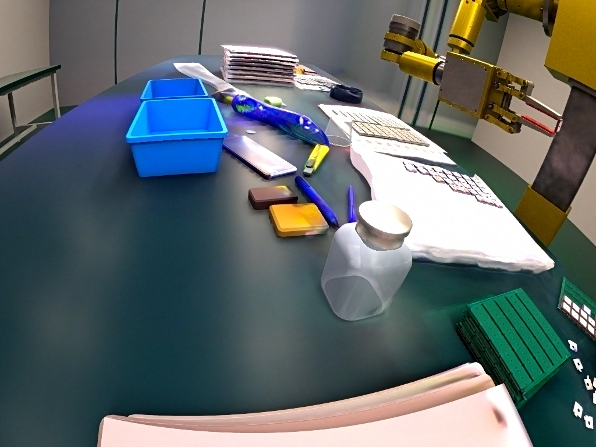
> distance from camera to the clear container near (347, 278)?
About 25.4 centimeters
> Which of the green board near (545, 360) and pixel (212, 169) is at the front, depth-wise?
The green board near (545, 360)
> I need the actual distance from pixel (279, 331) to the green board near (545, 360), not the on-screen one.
About 29.0 centimeters
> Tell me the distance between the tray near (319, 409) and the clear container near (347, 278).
About 11.5 centimeters
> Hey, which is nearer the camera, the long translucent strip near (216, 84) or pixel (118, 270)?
Pixel (118, 270)
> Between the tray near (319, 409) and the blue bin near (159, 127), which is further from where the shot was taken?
The blue bin
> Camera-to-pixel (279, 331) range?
About 26.3 centimeters
